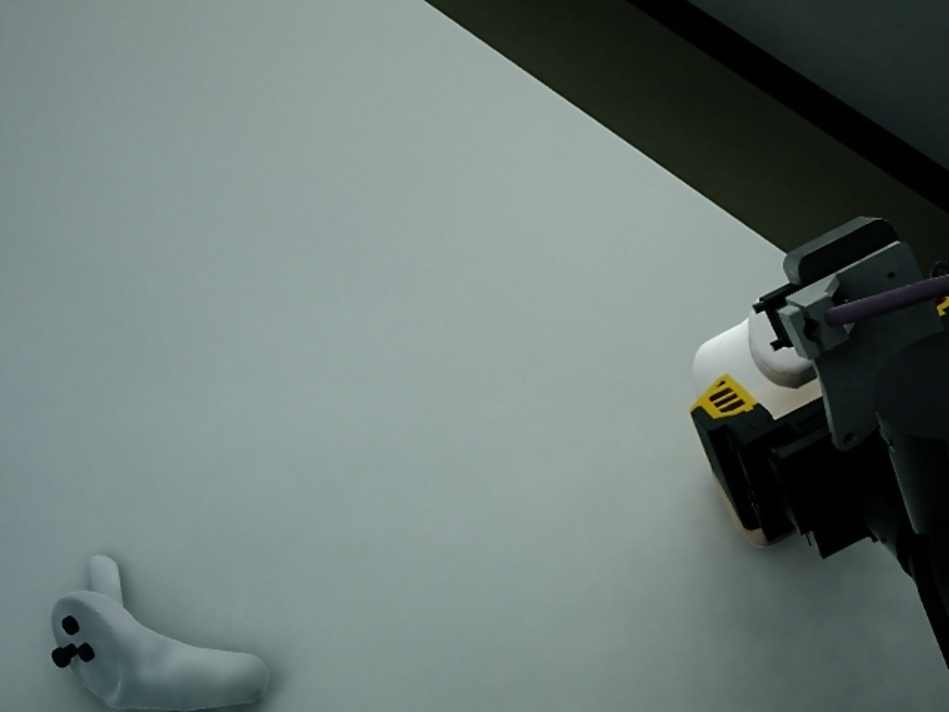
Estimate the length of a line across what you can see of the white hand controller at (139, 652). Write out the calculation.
Physical size ≈ 10.7 cm
Edge pixels: (59, 598), (219, 705)
Apparent size = √((219 − 59)² + (705 − 598)²) = 192 px
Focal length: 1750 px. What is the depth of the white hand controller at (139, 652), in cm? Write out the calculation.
Distance = focal length × physical size / apparent size = 1750 × 10.7 / 192 = 97.5 cm
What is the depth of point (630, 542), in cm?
98.0
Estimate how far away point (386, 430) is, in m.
1.03
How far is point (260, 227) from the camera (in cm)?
109.5
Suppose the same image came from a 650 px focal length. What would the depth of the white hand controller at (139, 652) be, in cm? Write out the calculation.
Distance = focal length × physical size / apparent size = 650 × 10.7 / 192 = 36.2 cm
